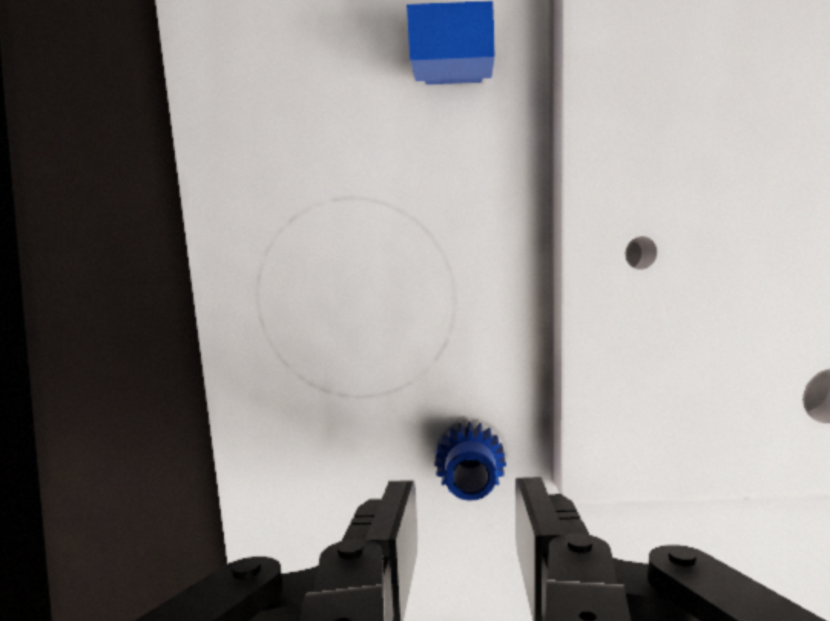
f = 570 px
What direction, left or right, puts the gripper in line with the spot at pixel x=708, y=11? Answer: right
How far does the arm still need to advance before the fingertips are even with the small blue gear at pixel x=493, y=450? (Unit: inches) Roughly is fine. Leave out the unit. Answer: 1
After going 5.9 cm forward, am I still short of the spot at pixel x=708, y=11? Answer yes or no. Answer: No
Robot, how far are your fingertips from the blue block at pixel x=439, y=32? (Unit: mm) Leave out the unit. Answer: 123
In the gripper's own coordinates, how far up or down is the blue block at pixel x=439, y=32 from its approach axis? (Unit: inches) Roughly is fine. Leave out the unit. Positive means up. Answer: 5
